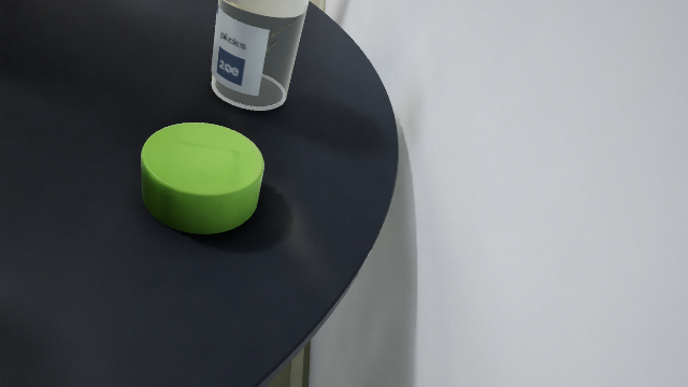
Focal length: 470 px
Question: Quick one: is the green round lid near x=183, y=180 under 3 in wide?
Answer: Yes.

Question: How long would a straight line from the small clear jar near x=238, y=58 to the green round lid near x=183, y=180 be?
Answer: 3.8 in.

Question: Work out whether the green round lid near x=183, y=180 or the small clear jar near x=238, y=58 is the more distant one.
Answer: The small clear jar.

